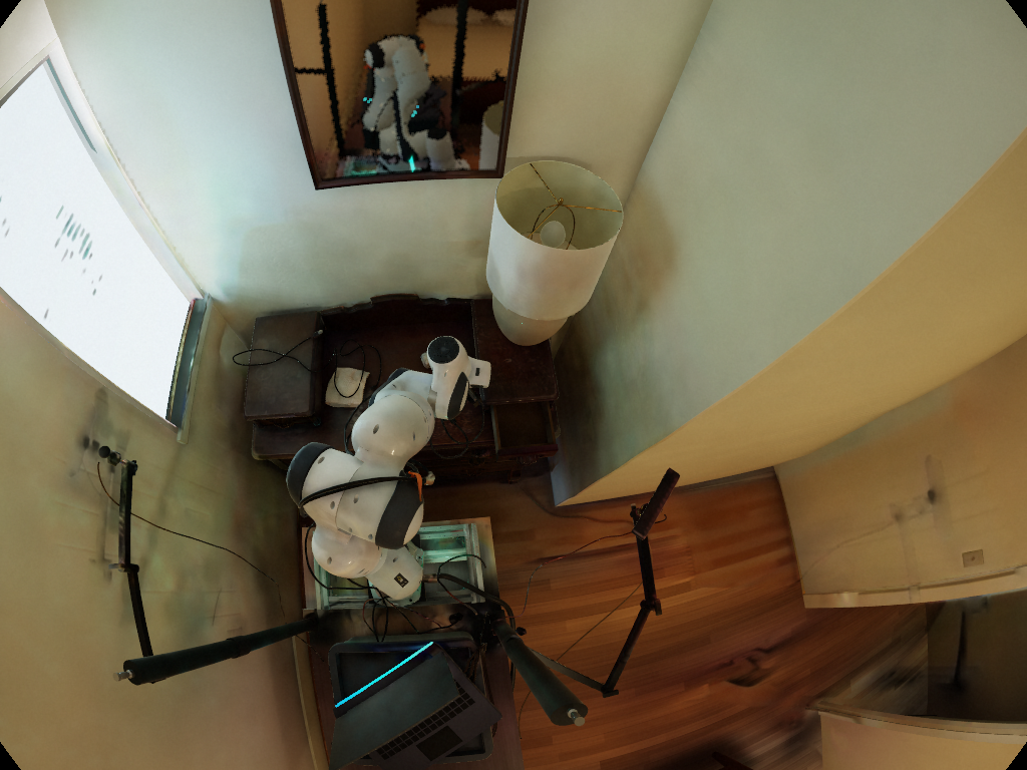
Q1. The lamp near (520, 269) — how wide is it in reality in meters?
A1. I'd estimate 0.267 m.

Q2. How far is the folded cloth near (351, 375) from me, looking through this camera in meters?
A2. I'd estimate 1.376 m.

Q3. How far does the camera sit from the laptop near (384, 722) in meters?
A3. 0.688 m or so.

